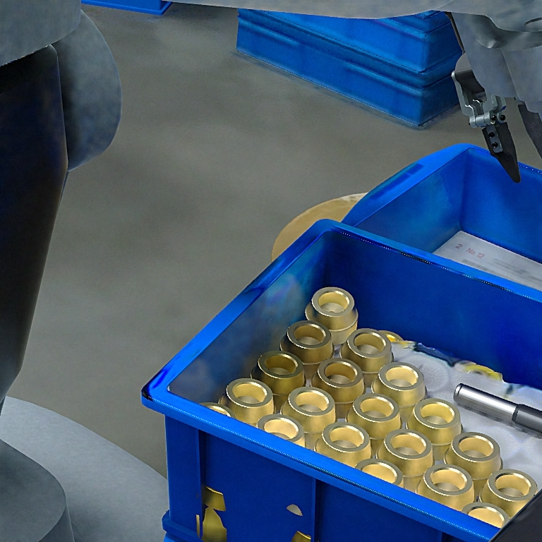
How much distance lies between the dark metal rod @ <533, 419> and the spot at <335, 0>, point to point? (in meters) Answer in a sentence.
My estimate is 0.500 m.
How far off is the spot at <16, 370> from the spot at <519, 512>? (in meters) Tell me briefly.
Just about 0.556 m.
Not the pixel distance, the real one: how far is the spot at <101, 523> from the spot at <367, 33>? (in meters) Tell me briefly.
~1.446 m
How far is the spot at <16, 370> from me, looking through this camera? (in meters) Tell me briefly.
Maybe 1.220 m.
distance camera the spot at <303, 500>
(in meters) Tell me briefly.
0.942 m.
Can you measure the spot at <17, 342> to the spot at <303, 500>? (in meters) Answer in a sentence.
I'd say 0.343 m.
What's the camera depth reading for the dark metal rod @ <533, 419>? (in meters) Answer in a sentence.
The depth is 1.038 m.
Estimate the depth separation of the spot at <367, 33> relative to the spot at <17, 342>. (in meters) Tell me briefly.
Just about 1.493 m.
